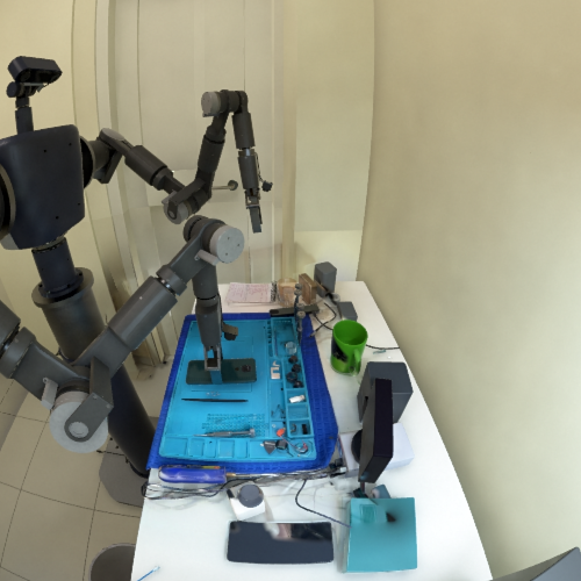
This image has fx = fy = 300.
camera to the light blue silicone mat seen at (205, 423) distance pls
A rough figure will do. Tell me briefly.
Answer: Roughly 22 inches from the viewpoint.
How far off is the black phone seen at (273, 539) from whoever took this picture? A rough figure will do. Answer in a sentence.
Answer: I'd say 14 inches.
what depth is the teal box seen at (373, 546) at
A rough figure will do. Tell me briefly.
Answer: About 13 inches from the camera.
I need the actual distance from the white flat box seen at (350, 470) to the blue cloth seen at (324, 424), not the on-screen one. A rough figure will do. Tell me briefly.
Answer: Straight line: 5 inches.
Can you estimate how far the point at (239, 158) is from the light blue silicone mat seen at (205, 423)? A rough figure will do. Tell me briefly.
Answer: Around 23 inches, point to point.
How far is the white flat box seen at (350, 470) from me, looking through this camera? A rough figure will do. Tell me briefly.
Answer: Close to 18 inches.
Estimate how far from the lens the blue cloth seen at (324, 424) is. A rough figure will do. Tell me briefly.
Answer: Looks like 23 inches.
